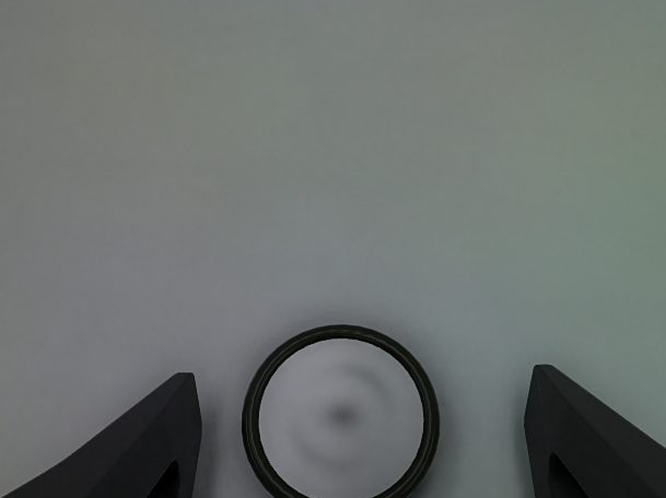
sensor-to-surface at (653, 286) distance: 5.5 in
the surface at (92, 375) depth from viewpoint: 5.3 in
camera depth of the surface at (586, 398): 3.6 in
camera proximity the surface at (202, 211) vs the surface at (378, 12): the surface at (202, 211)
camera-to-surface at (166, 99) distance: 6.6 in
distance from camera to the surface at (556, 78): 6.6 in
line length the surface at (556, 78) to the surface at (653, 286): 2.4 in
